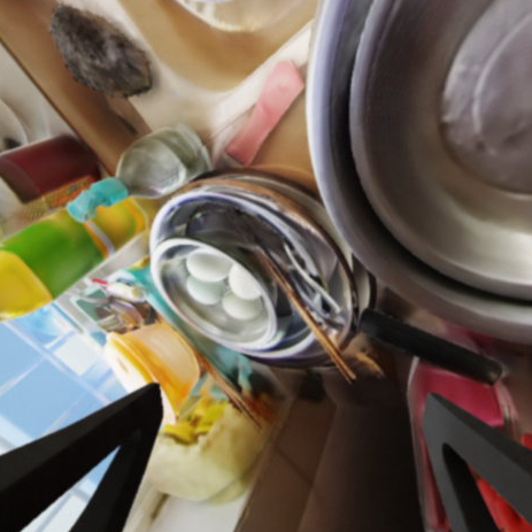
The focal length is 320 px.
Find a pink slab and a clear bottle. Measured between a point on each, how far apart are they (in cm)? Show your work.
Pink slab: pixel (277, 95), depth ≈ 33.7 cm
Clear bottle: pixel (148, 164), depth ≈ 37.0 cm
Difference in the image plane ≈ 16.3 cm
Depth difference = 37.0 − 33.7 = 3.3 cm
Straight-line distance = √(difference in the image plane² + depth difference²) = √(16.3² + 3.3²) = 16.6 cm
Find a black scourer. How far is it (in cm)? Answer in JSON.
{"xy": [98, 56], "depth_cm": 35.7}
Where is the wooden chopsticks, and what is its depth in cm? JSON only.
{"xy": [283, 280], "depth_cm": 35.1}
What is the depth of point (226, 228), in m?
0.382
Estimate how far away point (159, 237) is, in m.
0.379
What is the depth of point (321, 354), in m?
0.410
